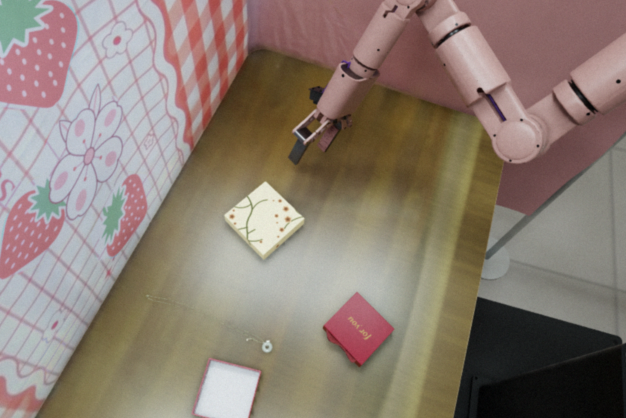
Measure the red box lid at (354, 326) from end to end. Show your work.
Real size: about 8.5 cm
Edge pixels: (338, 310), (376, 349)
Apparent size = sqrt((376 - 338)^2 + (349 - 310)^2) = 54 px
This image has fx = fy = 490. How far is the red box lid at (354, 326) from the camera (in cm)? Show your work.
Distance from the camera = focal length * real size / apparent size = 490 * 8.5 / 54 = 77.1 cm
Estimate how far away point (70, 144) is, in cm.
57.7
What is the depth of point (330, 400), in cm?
77.0
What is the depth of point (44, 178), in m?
0.543
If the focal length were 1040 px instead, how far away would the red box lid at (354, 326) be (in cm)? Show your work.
Distance from the camera = focal length * real size / apparent size = 1040 * 8.5 / 54 = 163.7 cm
